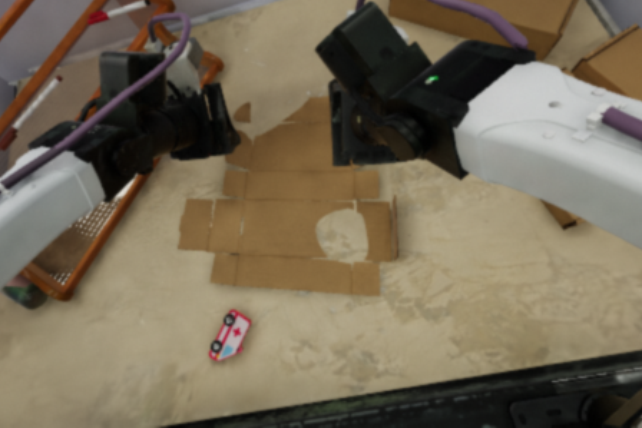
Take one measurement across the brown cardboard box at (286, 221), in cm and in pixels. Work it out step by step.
Physical span ≈ 30.0 cm
Edges: (282, 289), (295, 111)
Span in the image = √((295 - 282)² + (289 - 111)²) = 178 px
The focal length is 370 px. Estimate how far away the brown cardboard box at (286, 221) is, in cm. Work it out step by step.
Depth = focal length × physical span / span in the image = 370 × 30.0 / 178 = 62.4 cm
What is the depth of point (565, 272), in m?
0.488
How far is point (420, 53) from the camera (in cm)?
29.2
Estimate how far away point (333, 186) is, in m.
0.592
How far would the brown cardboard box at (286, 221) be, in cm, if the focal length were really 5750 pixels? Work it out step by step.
Depth = focal length × physical span / span in the image = 5750 × 30.0 / 178 = 969.1 cm
